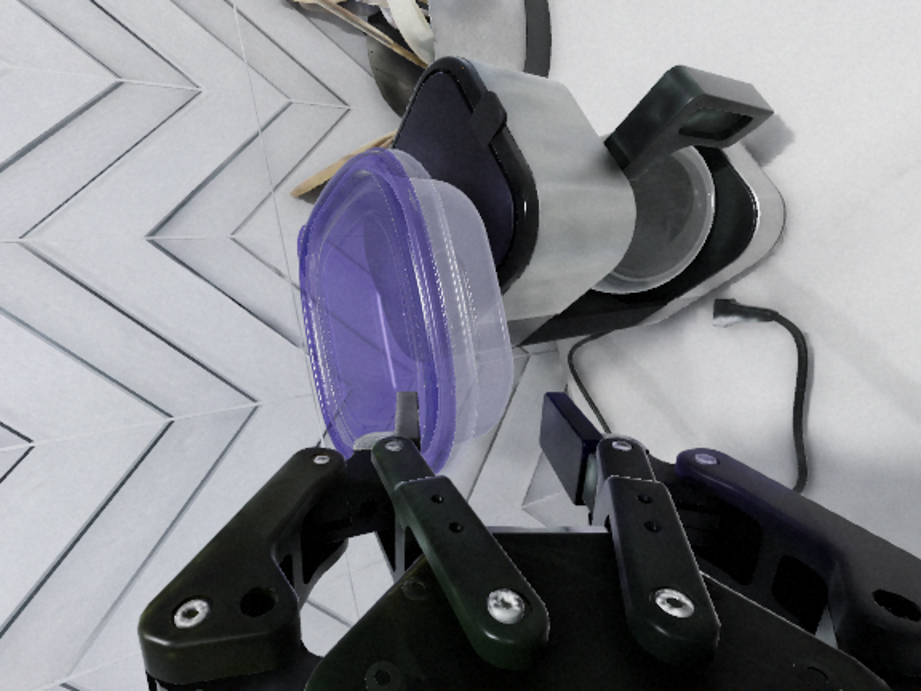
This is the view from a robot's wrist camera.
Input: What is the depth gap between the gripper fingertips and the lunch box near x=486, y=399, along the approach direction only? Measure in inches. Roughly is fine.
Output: About 2 in along the axis.
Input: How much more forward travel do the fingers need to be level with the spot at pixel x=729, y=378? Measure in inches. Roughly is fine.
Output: The spot at pixel x=729, y=378 is 8 in ahead.
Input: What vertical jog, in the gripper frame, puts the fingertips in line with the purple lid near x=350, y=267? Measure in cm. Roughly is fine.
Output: It's 4 cm up in the gripper's frame.
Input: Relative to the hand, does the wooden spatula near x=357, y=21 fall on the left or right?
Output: Should be left.
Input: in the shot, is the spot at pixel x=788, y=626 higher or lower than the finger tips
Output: The spot at pixel x=788, y=626 is lower in the shot.
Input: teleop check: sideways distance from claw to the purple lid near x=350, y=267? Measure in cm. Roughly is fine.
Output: Just about 6 cm to the left.
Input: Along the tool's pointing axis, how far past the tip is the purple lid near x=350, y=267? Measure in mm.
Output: The purple lid near x=350, y=267: 118 mm.
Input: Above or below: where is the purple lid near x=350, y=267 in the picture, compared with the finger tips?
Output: The purple lid near x=350, y=267 appears above the finger tips in the picture.
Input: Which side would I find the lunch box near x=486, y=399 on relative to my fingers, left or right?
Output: That's right.
